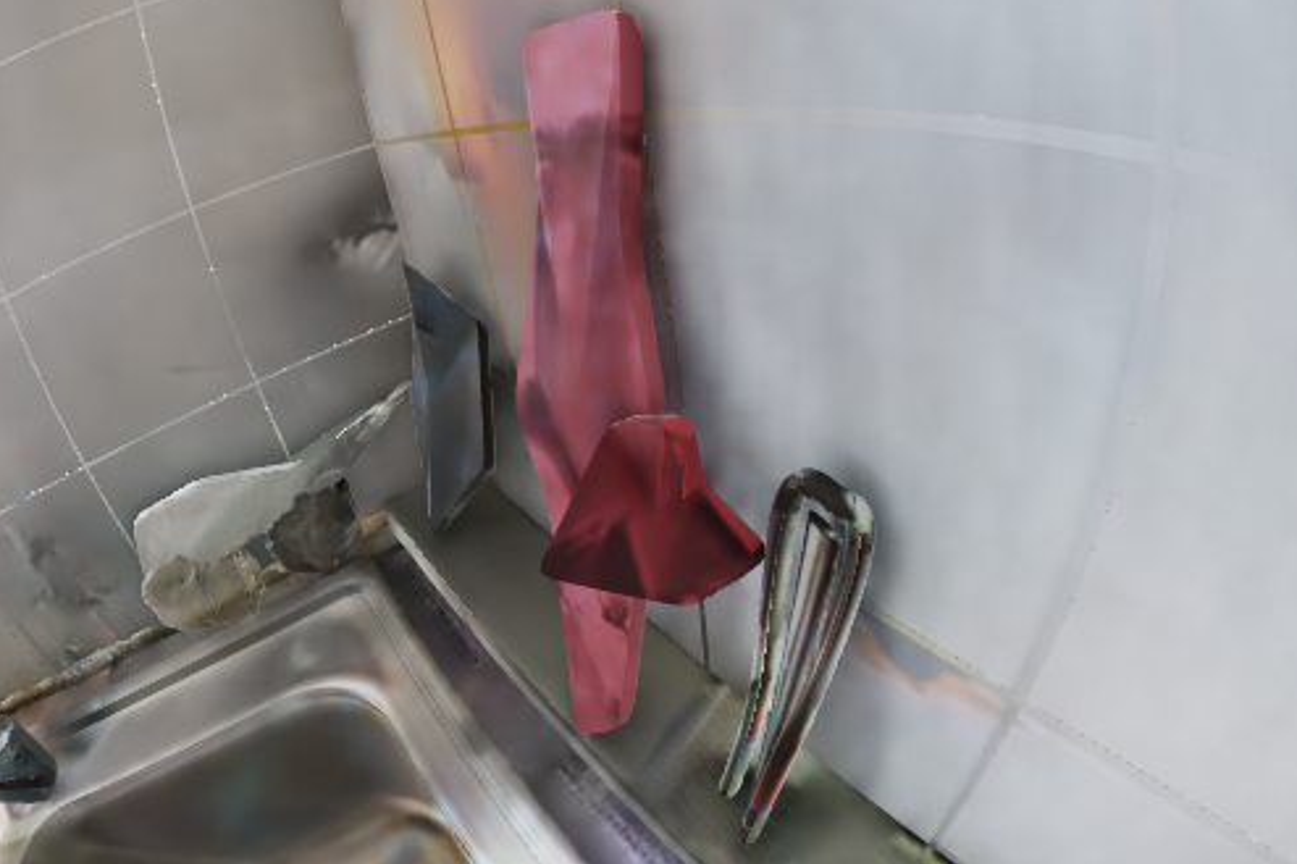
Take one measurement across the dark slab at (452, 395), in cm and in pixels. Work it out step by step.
True size ≈ 13.2 cm
Opposite edges: (445, 291), (461, 509)
Apparent size = √((461 - 445)² + (509 - 291)²) = 219 px
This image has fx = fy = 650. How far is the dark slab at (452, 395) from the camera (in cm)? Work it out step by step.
Depth = focal length × true size / apparent size = 650 × 13.2 / 219 = 39.2 cm
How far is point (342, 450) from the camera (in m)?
0.429
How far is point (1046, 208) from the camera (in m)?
0.094
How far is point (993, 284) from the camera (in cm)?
11.1
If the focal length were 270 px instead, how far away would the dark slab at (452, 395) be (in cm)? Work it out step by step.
Depth = focal length × true size / apparent size = 270 × 13.2 / 219 = 16.3 cm
